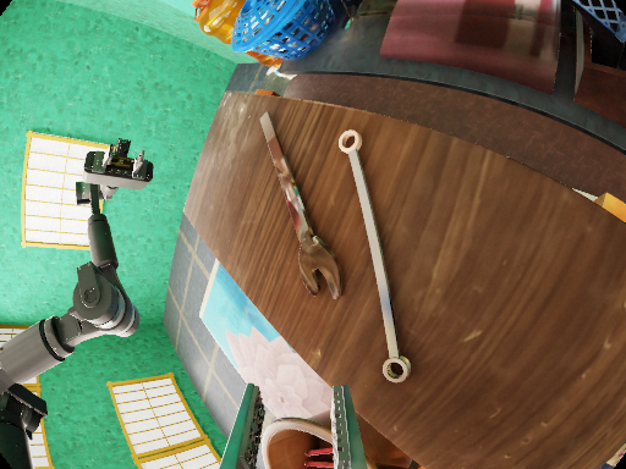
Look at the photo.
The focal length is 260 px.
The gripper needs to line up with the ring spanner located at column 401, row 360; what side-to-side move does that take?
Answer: right by 2.6 inches
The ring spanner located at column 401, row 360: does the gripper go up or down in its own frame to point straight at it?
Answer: down
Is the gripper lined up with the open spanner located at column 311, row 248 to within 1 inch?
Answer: no
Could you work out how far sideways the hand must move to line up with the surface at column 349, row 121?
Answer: right by 1.4 inches
